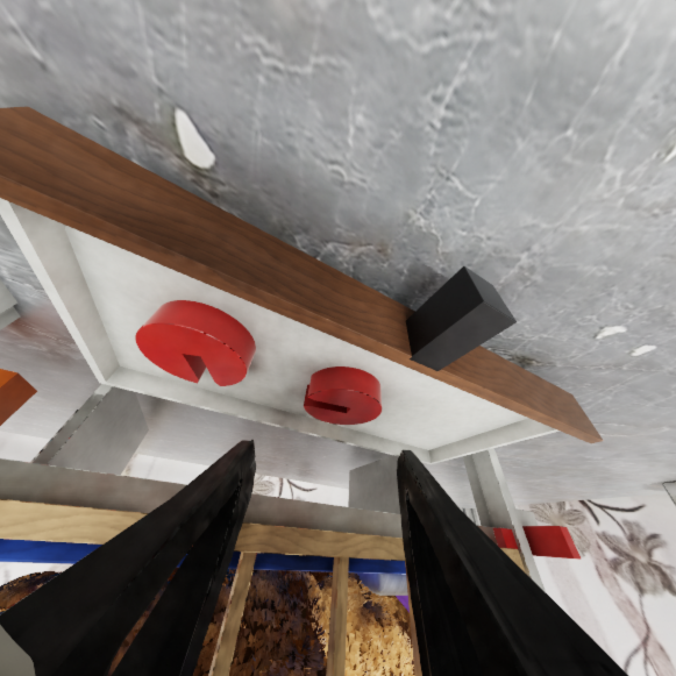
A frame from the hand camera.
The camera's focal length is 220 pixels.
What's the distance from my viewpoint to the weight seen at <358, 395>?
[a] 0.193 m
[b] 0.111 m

b

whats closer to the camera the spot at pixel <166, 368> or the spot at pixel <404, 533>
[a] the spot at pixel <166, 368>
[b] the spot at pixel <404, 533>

b

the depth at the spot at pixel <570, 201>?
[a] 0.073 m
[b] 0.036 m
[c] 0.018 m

a

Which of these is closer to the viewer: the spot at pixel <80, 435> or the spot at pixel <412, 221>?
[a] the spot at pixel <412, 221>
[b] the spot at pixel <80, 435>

a

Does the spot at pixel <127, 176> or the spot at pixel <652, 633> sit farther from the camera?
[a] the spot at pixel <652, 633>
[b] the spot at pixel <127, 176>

a

